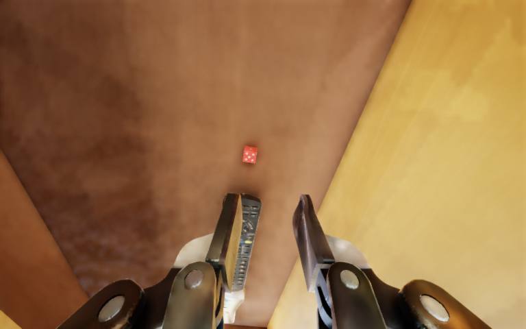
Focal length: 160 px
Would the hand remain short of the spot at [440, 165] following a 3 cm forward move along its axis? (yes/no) No
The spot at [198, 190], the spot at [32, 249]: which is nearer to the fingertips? spot at [198, 190]
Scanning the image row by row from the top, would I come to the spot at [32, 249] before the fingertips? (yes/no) No
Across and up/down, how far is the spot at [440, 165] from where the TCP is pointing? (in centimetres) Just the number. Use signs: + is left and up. -10.2, 1.8
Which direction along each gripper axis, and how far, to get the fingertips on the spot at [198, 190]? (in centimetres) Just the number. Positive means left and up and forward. 9.0, -7.3, 10.9
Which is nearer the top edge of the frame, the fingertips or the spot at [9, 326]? The fingertips
